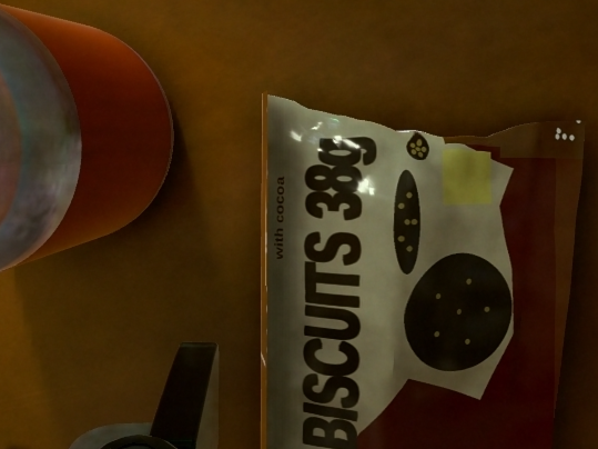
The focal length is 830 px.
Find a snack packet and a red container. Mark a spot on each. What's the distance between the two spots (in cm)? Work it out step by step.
Snack packet: pixel (421, 296), depth ≈ 17.2 cm
Red container: pixel (80, 178), depth ≈ 15.5 cm
Gap across the image ≈ 6.9 cm
Depth gap = 17.2 − 15.5 = 1.7 cm
Straight-line distance = √(gap across the image² + depth gap²) = √(6.9² + 1.7²) = 7.1 cm
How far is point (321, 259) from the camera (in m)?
0.175
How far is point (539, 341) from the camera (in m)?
0.186
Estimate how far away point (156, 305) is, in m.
0.216
